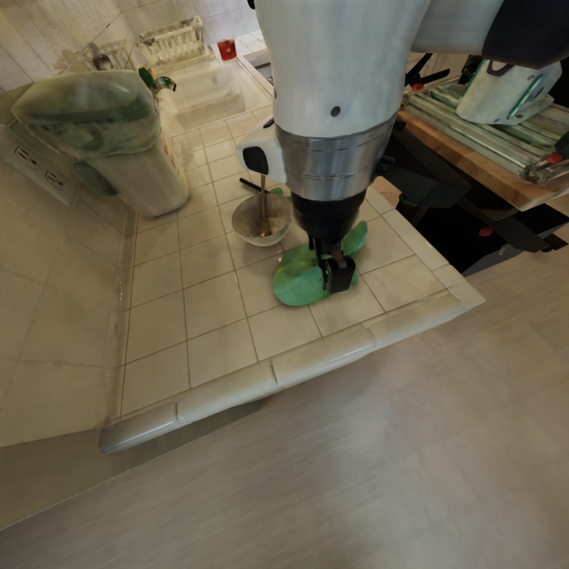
Need depth of the spoon at (261,228) from the camera. -> about 41.0 cm
What is the direct line distance between the bin at (110,105) and the point at (30,496)? -> about 53.9 cm
Give the 3D distance separating the spoon at (261,228) and the red tub at (229,46). -> about 151.4 cm
i need the depth for the point at (133,293) -> about 39.7 cm
Distance between the point at (281,285) and the dish rack at (199,53) please -> about 188.5 cm
I want to know how far the point at (201,292) is from the camera. -> about 37.4 cm
